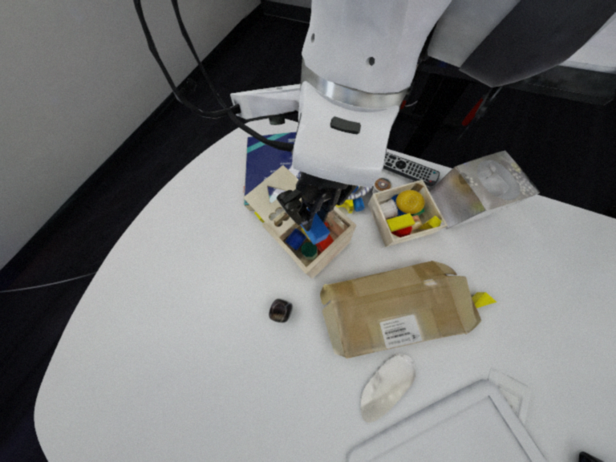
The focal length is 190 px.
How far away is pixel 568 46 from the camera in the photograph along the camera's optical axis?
11.9 cm

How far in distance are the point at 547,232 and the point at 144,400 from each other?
41.63 inches

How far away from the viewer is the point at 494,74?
144 millimetres

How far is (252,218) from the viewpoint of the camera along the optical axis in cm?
55.5

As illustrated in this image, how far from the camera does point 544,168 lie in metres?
1.285

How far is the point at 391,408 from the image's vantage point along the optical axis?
15.12 inches

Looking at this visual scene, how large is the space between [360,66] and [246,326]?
522 millimetres

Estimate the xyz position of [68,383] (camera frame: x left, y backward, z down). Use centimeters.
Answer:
(60.0, -46.4, 38.3)

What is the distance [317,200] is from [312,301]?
307 millimetres

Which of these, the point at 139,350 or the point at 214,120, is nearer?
the point at 139,350

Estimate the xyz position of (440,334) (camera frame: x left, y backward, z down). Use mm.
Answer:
(-270, -376, 209)

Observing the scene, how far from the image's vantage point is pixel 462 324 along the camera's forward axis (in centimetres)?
37.7

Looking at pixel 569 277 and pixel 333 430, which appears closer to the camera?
pixel 333 430

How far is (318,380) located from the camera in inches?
16.29

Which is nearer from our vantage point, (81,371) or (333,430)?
(333,430)

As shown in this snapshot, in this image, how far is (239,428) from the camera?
40.1 centimetres

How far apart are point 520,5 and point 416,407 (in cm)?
57.8

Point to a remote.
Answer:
(405, 171)

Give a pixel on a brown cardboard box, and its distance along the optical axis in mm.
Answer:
(419, 294), 395 mm
